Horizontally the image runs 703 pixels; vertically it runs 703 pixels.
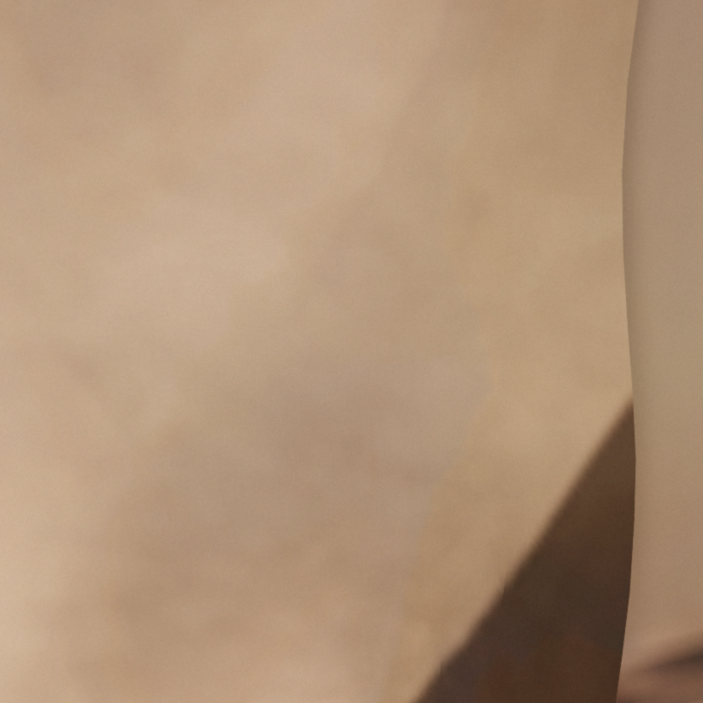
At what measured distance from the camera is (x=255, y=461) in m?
0.099

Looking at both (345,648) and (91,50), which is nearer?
(91,50)

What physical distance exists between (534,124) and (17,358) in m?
0.042

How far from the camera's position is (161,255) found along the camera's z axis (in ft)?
0.292

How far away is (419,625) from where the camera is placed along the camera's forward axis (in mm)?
108

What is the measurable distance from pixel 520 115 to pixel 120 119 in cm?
2.8

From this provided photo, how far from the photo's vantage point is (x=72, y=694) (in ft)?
0.362

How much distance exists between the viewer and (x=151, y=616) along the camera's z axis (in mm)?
107

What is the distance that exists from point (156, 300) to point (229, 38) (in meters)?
0.021

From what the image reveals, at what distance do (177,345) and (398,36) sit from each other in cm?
2.9

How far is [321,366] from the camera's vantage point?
0.312 feet

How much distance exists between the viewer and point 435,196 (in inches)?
3.46

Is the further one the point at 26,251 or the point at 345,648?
the point at 345,648

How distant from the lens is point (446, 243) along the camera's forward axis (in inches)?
3.53

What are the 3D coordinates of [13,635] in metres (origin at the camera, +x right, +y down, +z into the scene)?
(-0.029, 0.025, 0.106)

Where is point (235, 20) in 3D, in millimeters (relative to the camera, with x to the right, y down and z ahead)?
(-8, -22, 80)

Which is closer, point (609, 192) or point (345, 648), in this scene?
point (609, 192)

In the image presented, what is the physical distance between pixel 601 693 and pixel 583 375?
2.8cm

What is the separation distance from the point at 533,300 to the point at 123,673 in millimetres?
51

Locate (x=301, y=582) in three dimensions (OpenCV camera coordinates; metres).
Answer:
(-0.004, 0.020, 0.105)

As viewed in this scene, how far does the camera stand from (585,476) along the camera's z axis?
9.7 centimetres
